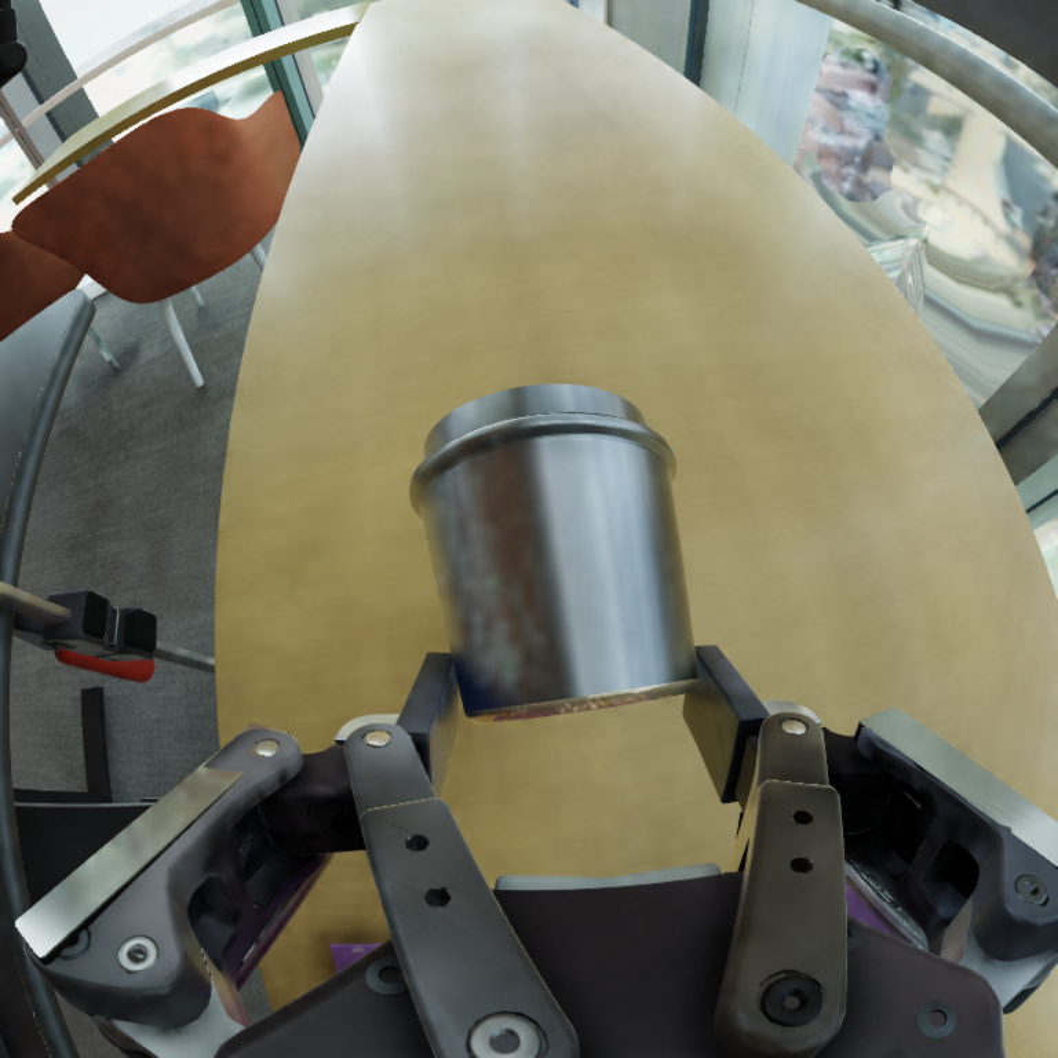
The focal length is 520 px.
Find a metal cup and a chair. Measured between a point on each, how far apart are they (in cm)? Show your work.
Metal cup: at (577, 532), depth ~ 10.4 cm
Chair: at (196, 226), depth ~ 79.6 cm
Offset across the image ~ 95.5 cm
Depth offset = 79.6 - 10.4 = 69.2 cm
Distance = sqrt(offset across the image**2 + depth offset**2) = sqrt(95.5**2 + 69.2**2) = 117.9 cm
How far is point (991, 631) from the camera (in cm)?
18.8
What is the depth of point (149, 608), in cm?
100.3
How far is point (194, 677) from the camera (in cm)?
93.6
